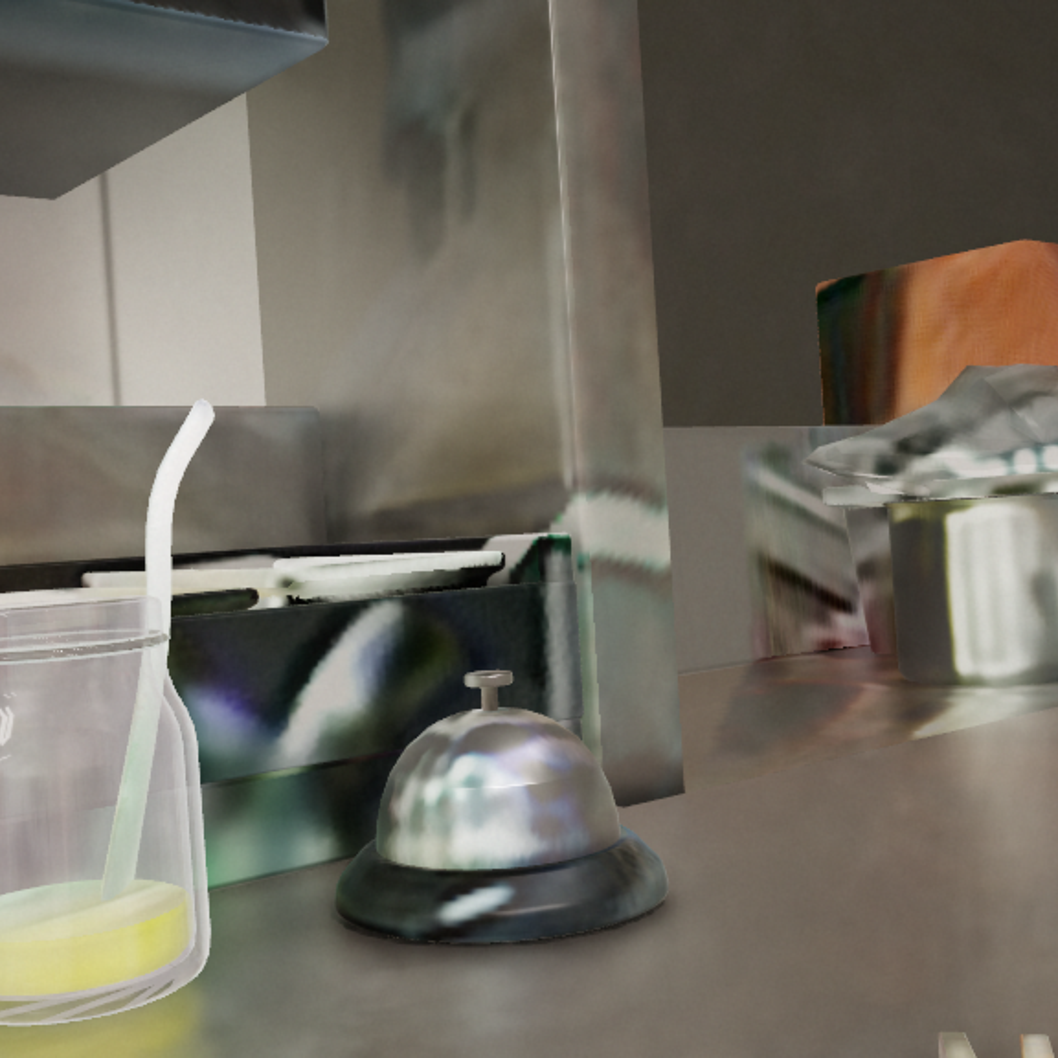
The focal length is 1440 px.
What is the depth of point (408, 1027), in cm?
26.7
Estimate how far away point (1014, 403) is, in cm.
98.2
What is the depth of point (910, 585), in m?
0.880
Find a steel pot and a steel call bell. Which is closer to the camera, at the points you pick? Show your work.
Steel pot: pixel (1000, 597), depth ≈ 84.3 cm
Steel call bell: pixel (533, 866), depth ≈ 32.6 cm
Depths: 32.6 < 84.3
Closer: steel call bell
